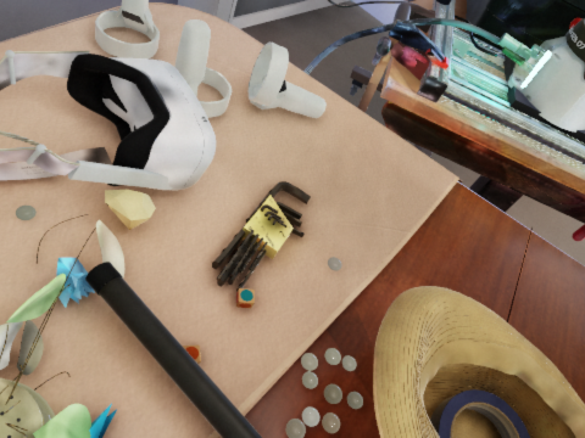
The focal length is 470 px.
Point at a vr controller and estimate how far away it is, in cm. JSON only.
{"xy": [194, 45], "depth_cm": 61.3}
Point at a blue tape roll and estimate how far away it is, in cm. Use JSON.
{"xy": [482, 405], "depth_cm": 50.6}
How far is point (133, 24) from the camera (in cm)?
74.5
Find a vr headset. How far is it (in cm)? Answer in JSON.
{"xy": [165, 159], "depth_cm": 51.3}
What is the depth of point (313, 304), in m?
0.555
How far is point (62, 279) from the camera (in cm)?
41.9
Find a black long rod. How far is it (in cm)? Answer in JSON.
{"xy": [137, 318], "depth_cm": 42.5}
